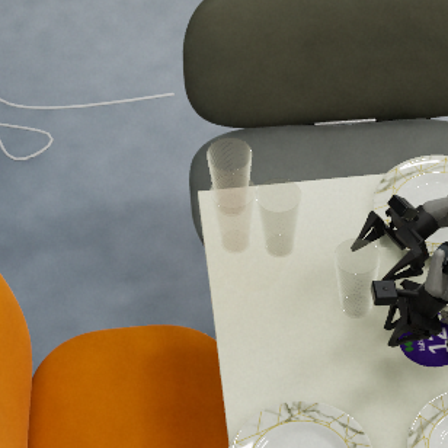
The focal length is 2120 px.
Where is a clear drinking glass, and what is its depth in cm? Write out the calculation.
Position in the image: (239, 221)
Edges: (230, 174), (243, 251)
Size in pixels = sqrt((243 - 230)^2 + (251 - 174)^2) = 78 px
Actual size: about 15.3 cm
Distance = focal length * actual size / size in pixels = 2120 * 15.3 / 78 = 415.8 cm
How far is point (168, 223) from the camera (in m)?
4.987
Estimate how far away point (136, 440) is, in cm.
401.4
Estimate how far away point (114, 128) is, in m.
5.165
